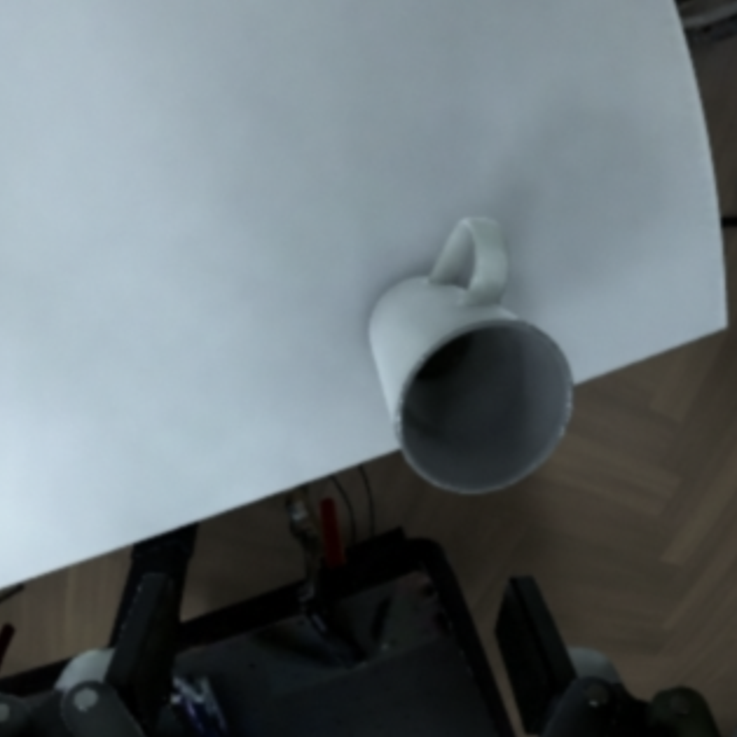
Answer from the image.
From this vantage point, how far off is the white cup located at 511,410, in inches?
11.3in

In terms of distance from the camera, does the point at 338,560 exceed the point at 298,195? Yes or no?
yes

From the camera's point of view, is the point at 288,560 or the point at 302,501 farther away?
the point at 288,560

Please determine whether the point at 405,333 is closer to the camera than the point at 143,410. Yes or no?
yes

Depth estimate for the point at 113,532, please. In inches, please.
14.8in

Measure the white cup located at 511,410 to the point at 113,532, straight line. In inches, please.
11.9in

